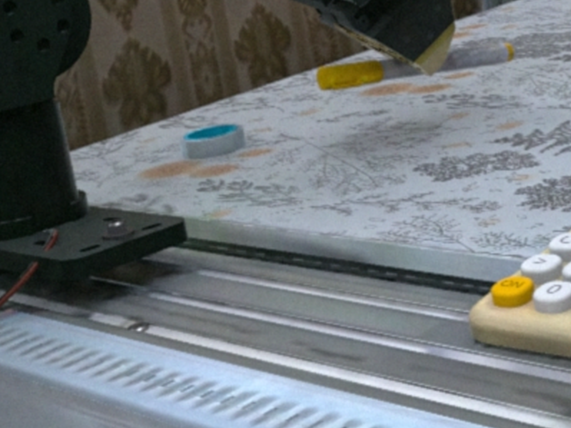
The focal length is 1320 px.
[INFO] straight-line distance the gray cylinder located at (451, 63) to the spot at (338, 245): 8.7 inches
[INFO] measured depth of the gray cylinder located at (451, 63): 32.5 inches
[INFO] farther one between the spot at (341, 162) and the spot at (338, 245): The spot at (341, 162)
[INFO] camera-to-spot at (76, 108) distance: 43.0 inches
